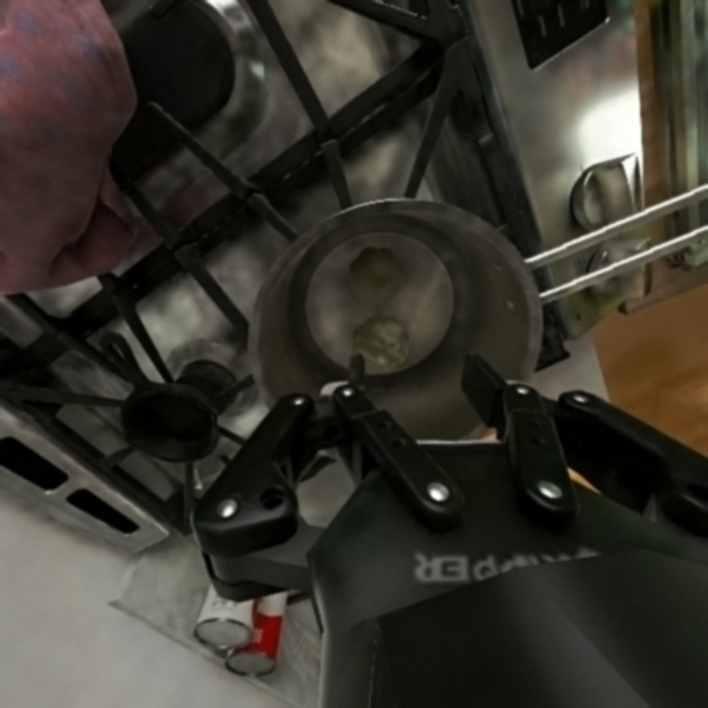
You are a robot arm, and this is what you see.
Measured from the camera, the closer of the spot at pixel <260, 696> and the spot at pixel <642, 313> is the spot at pixel <260, 696>.
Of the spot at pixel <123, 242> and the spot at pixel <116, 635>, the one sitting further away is the spot at pixel <116, 635>.
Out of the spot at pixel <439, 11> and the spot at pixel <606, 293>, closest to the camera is the spot at pixel <439, 11>.
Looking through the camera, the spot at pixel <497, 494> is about 78 mm away.
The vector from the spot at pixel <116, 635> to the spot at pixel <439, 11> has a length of 676 mm.
